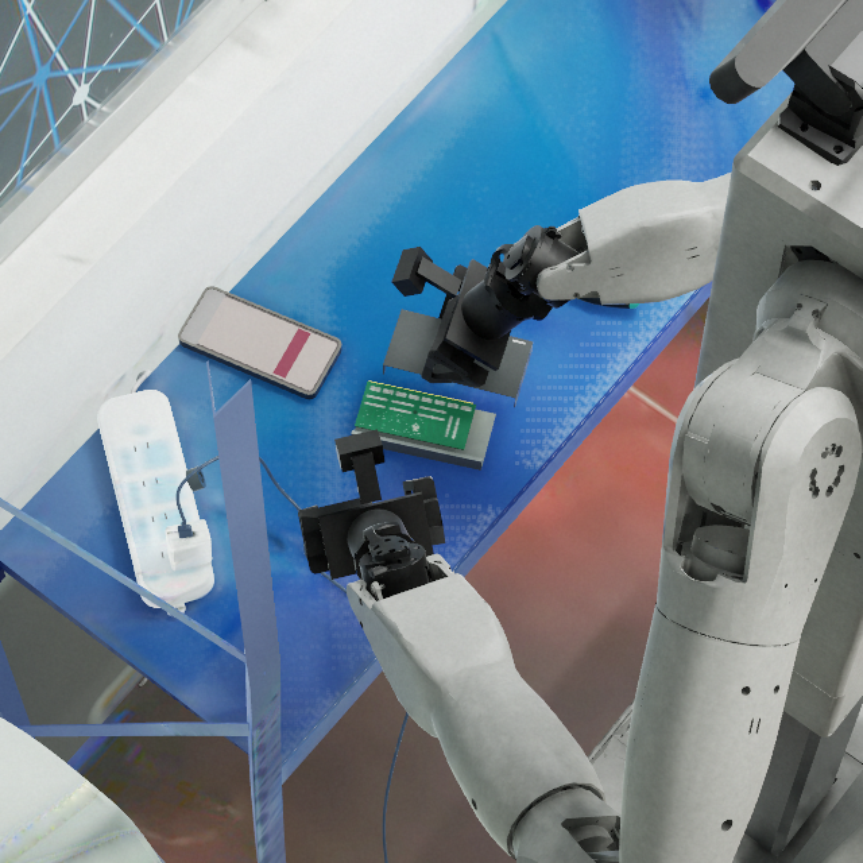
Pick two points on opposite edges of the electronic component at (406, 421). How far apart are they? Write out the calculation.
Real size ~ 14.1 cm
Endpoints: (358, 411), (489, 439)
Size in pixels = sqrt((489 - 358)**2 + (439 - 411)**2) = 134 px
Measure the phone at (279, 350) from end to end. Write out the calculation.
Real size ~ 16.9 cm
Endpoints: (190, 312), (330, 372)
Size in pixels = sqrt((330 - 190)**2 + (372 - 312)**2) = 152 px
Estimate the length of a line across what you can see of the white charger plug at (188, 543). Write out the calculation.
Real size ~ 4.4 cm
Endpoints: (167, 549), (210, 538)
Size in pixels = sqrt((210 - 167)**2 + (549 - 538)**2) = 44 px
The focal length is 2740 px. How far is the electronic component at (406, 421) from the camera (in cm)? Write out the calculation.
Distance = focal length * real size / size in pixels = 2740 * 14.1 / 134 = 288.3 cm
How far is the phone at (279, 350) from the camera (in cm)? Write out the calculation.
Distance = focal length * real size / size in pixels = 2740 * 16.9 / 152 = 304.6 cm
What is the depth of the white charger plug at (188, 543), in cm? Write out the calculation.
Distance = focal length * real size / size in pixels = 2740 * 4.4 / 44 = 274.0 cm
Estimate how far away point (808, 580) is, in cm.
207.8
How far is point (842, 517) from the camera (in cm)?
208.4
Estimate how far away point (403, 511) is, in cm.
262.8
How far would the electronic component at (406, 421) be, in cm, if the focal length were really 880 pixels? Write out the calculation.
Distance = focal length * real size / size in pixels = 880 * 14.1 / 134 = 92.6 cm
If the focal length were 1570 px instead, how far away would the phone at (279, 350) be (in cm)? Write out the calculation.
Distance = focal length * real size / size in pixels = 1570 * 16.9 / 152 = 174.6 cm
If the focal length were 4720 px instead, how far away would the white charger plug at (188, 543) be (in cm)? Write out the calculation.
Distance = focal length * real size / size in pixels = 4720 * 4.4 / 44 = 472.0 cm
